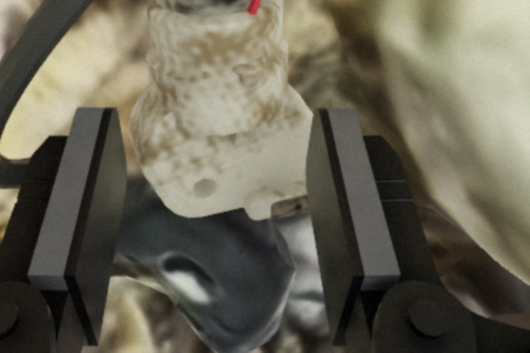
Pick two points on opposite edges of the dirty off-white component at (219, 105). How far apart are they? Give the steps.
Real span ~ 4.0 cm
Endpoints: (134, 105), (307, 105)
Apparent span = 307 - 134 = 173 px
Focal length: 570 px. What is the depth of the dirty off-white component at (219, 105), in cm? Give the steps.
Distance = focal length * real span / apparent span = 570 * 4.0 / 173 = 13.2 cm
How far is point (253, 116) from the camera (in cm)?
12.0
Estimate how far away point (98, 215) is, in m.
0.093
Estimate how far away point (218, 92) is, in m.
0.115
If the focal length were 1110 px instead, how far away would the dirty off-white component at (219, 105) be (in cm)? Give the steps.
Distance = focal length * real span / apparent span = 1110 * 4.0 / 173 = 25.7 cm
